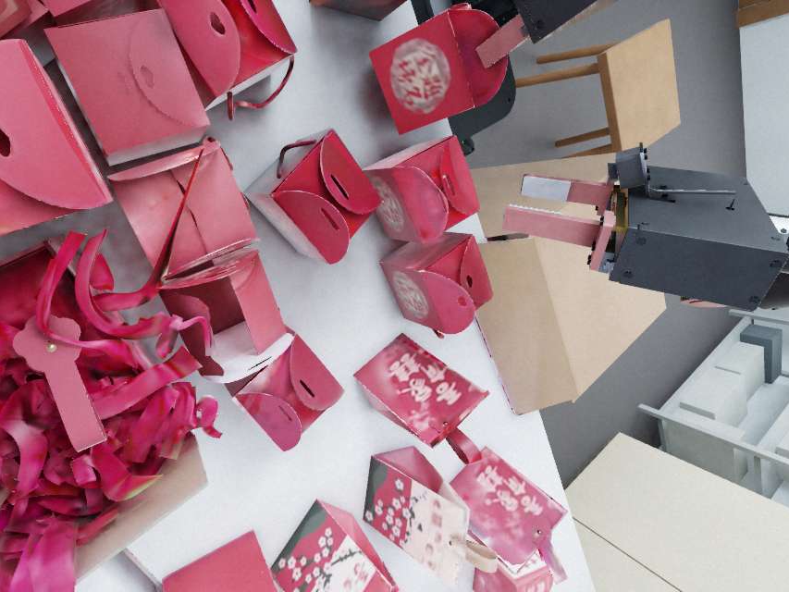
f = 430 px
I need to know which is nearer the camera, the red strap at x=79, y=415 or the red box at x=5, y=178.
The red box
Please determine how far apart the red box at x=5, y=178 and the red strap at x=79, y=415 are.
Roughly 151 millimeters
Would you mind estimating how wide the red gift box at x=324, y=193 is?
Roughly 110 millimeters
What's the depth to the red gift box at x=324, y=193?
Roughly 421 millimeters
